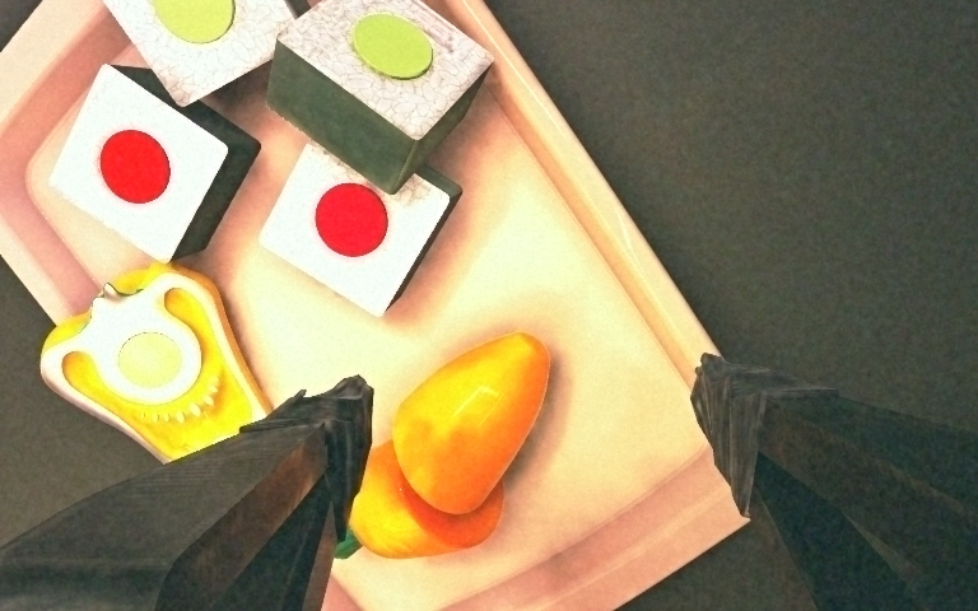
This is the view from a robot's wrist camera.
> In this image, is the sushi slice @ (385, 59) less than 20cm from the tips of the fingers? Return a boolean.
true
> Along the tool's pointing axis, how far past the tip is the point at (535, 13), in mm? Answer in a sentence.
Along where the gripper points, the separation between its tips and the point at (535, 13) is 80mm.
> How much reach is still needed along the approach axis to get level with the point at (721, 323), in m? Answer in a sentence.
In the gripper's forward direction, the gap from the tips to the point at (721, 323) measures 0.052m.
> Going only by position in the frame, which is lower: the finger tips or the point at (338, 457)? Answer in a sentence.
The point at (338, 457) is lower in the frame.
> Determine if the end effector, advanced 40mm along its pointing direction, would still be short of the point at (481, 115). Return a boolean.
true
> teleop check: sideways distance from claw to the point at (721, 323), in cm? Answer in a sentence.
The lateral move that lines the hand up with the point at (721, 323) is 5.6cm to the right.
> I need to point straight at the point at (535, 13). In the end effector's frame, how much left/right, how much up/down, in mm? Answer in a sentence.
It's 5mm to the right and 58mm up in the gripper's frame.
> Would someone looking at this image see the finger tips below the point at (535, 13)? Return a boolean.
True.
